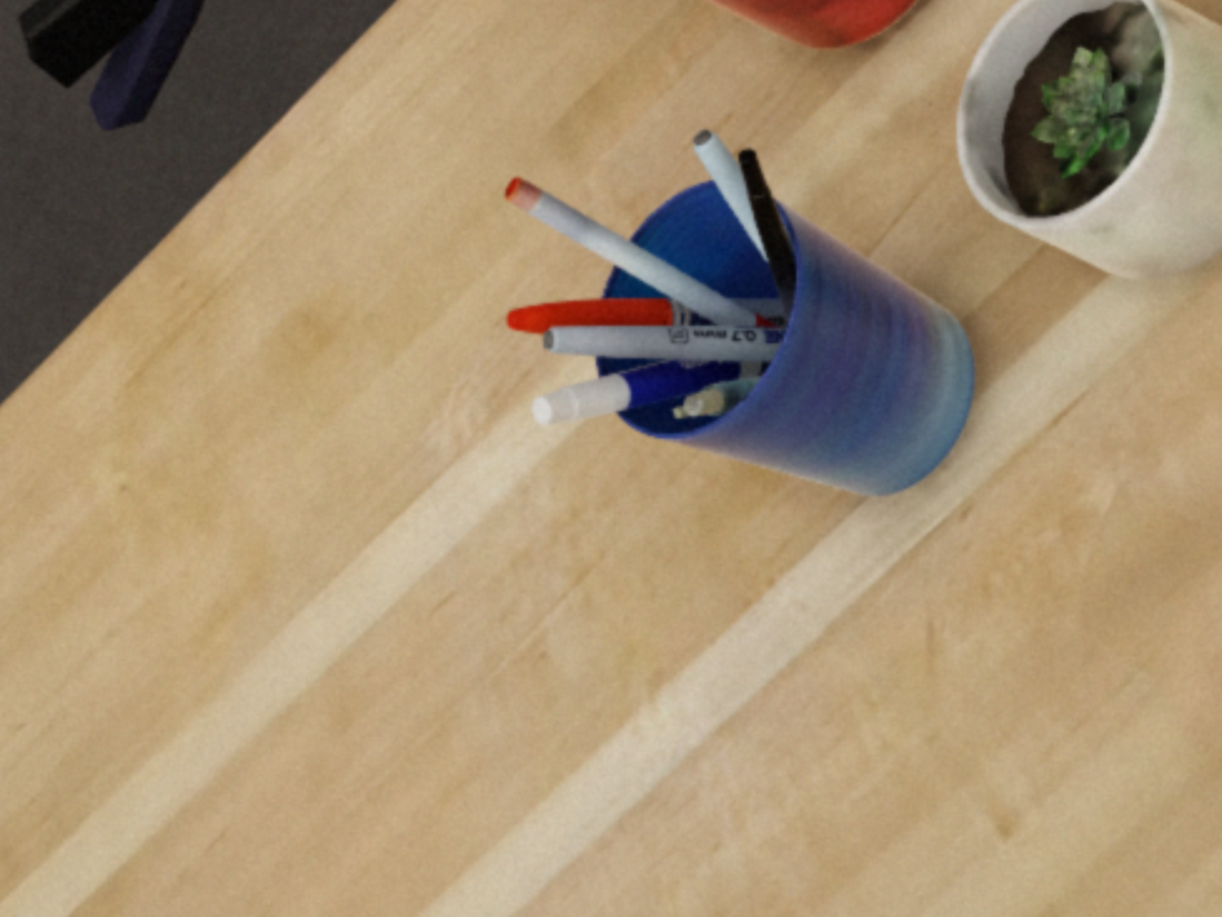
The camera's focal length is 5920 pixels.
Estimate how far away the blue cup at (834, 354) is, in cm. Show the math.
True size ≈ 7.0 cm
Edges: (761, 465), (889, 273)
Size in pixels = √((889 − 761)² + (465 − 273)²) = 231 px
Depth = focal length × true size ÷ size in pixels = 5920 × 7.0 ÷ 231 = 179.4 cm
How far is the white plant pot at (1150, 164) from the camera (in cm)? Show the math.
True size ≈ 7.8 cm
Edges: (1058, 247), (1179, 5)
Size in pixels = √((1179 − 1058)² + (247 − 5)²) = 271 px
Depth = focal length × true size ÷ size in pixels = 5920 × 7.8 ÷ 271 = 170.4 cm
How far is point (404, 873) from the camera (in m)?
1.908
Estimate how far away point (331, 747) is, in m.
1.952
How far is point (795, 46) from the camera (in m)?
1.895
